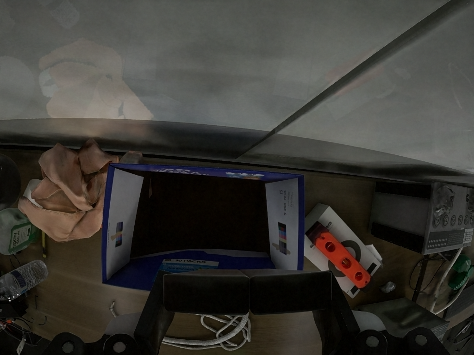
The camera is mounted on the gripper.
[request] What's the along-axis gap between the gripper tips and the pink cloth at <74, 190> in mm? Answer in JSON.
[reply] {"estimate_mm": 256}
